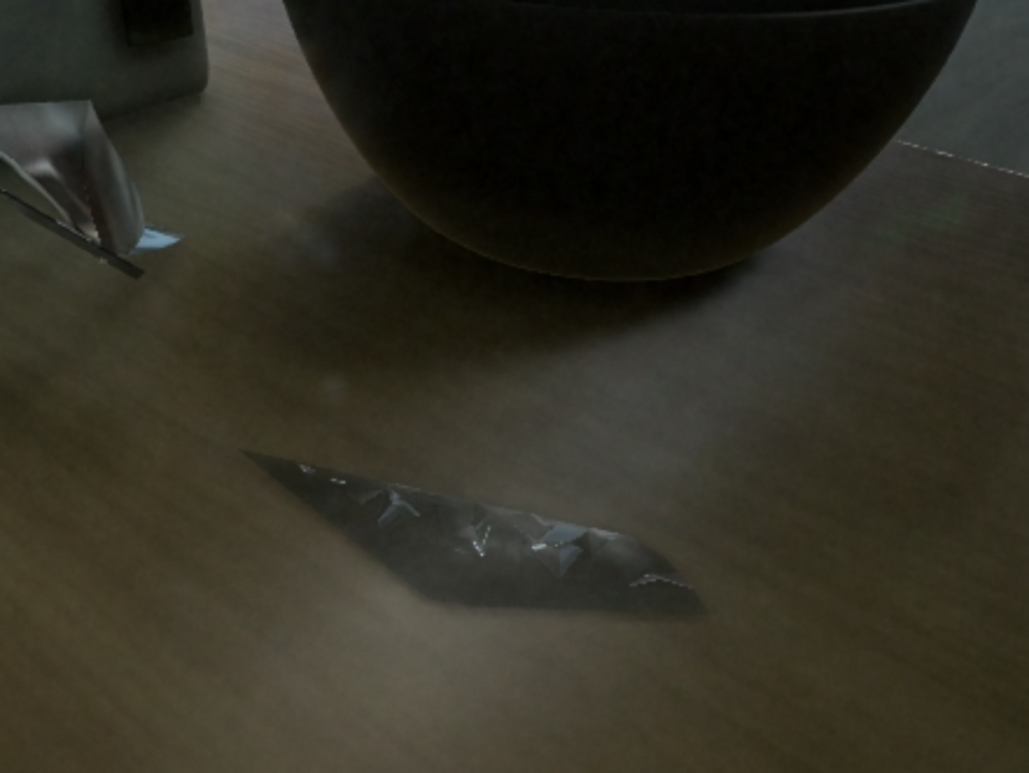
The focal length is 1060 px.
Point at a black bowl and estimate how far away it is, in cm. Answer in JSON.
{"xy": [579, 59], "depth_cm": 19.5}
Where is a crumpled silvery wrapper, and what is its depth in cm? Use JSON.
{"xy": [92, 209], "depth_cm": 23.3}
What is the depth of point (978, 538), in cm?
19.1
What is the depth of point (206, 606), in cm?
17.7
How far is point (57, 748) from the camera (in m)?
0.155
